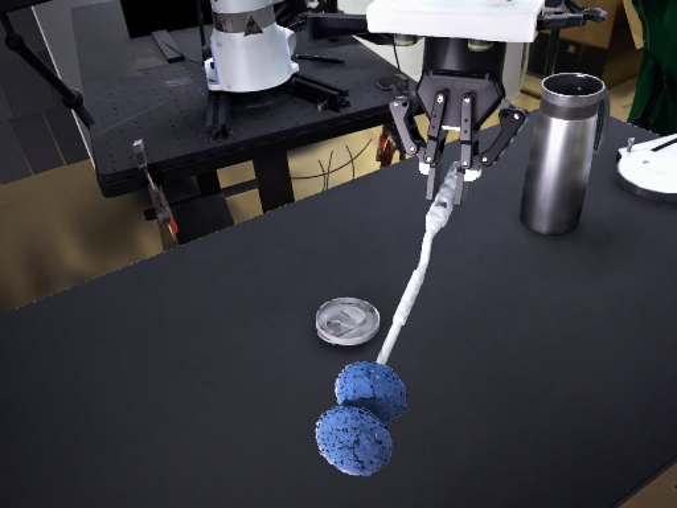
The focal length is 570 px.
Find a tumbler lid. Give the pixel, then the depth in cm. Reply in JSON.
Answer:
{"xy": [340, 323], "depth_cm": 76.7}

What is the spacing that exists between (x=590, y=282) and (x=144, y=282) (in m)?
0.667

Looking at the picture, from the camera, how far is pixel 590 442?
0.624 m

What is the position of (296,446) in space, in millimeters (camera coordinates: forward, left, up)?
(649, 47, -218)

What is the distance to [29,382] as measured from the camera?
0.757 m

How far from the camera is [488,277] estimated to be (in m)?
0.844

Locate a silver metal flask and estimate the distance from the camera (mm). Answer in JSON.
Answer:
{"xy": [549, 211], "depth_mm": 878}

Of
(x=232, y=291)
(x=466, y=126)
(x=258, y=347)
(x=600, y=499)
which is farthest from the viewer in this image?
(x=232, y=291)

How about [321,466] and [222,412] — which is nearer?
[321,466]

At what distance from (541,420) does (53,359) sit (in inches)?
25.06

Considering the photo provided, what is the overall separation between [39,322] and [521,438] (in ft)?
2.253

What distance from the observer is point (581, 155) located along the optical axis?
821 millimetres

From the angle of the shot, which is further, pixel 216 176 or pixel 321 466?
pixel 216 176

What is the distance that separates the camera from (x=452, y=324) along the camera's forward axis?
776 mm

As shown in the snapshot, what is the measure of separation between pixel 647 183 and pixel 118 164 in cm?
89.1

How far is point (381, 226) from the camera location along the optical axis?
37.93 inches

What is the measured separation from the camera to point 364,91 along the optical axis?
1.165 metres

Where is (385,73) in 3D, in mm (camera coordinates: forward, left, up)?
(1241, -101, 390)

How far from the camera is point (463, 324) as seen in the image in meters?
0.774
